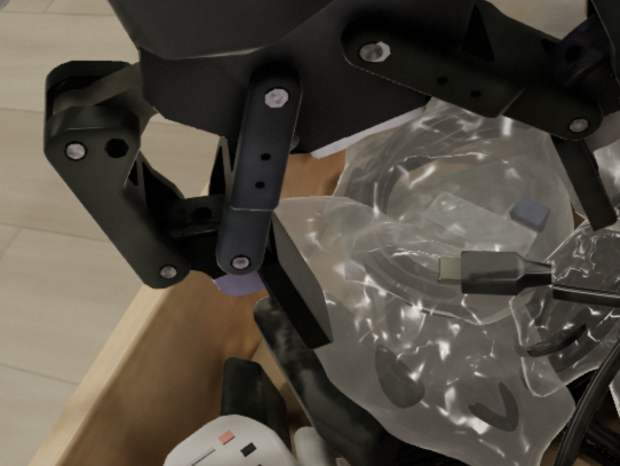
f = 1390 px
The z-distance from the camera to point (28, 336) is 195 cm.
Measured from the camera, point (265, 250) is 36 cm away.
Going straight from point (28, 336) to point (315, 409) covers 143 cm.
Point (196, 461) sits 59 cm from the camera.
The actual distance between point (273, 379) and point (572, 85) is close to 35 cm.
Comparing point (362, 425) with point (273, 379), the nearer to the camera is point (362, 425).
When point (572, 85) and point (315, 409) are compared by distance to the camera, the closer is point (572, 85).
